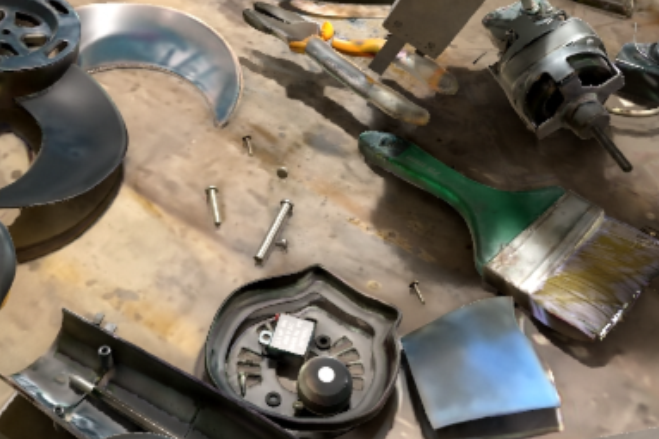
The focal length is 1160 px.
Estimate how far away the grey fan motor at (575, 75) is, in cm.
84.4
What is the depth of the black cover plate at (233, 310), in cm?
74.5
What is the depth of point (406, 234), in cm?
80.8
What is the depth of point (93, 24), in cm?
94.5
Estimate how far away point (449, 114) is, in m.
0.89
